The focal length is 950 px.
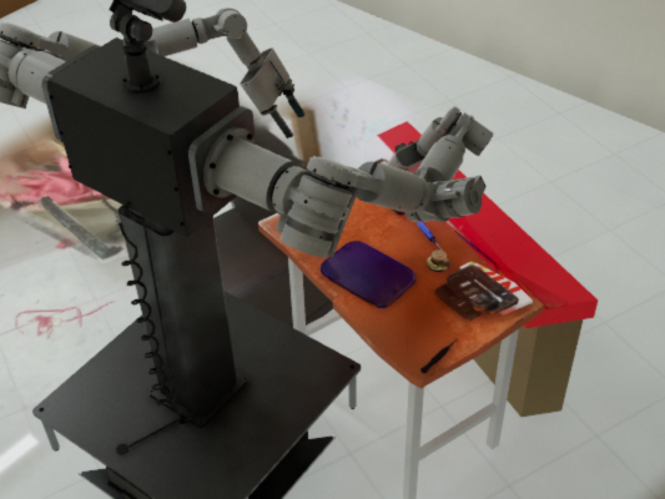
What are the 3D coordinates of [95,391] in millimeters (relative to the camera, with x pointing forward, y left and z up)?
(2292, 574, -343)

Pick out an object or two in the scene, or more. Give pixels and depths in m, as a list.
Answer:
- large dark brown phone (504, 296): 2.088 m
- dark brown rounded slab (464, 291): 2.093 m
- purple tray (347, 270): 2.178 m
- dark brown phone cover (470, 314): 2.068 m

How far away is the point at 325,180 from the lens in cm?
154.0

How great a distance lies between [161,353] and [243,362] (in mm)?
272

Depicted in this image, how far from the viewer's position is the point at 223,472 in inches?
83.40

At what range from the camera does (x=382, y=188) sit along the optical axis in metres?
1.632

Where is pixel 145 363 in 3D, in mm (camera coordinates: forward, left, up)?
(2351, 464, -283)

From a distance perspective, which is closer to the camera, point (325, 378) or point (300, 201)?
point (300, 201)

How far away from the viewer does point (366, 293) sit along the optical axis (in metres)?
2.122

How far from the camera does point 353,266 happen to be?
218.7 centimetres

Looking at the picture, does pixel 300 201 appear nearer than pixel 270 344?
Yes

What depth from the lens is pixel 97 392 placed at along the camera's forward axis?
2.289 meters

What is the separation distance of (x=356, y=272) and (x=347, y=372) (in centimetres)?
28.8

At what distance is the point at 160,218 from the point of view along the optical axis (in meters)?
1.751

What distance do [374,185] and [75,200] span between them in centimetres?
166.6

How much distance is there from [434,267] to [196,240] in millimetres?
574

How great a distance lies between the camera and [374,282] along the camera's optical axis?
214.7 centimetres

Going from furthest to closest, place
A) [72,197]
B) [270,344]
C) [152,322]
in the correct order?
[72,197]
[270,344]
[152,322]
